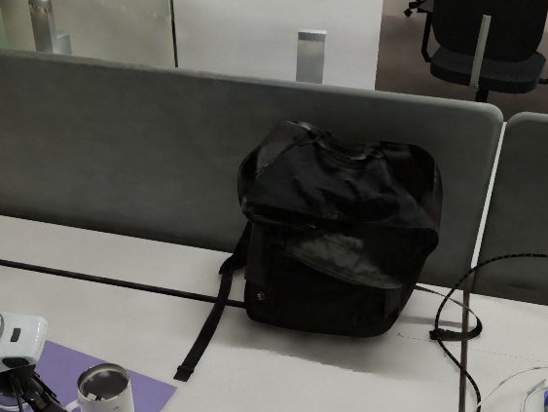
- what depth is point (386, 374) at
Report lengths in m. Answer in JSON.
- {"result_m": 1.3}
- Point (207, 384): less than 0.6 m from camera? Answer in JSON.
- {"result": false}
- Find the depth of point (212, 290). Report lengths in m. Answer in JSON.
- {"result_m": 1.5}
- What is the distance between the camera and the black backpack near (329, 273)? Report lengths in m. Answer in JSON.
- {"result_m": 1.3}
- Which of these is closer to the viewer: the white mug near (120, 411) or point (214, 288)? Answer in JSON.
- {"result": "white mug near (120, 411)"}
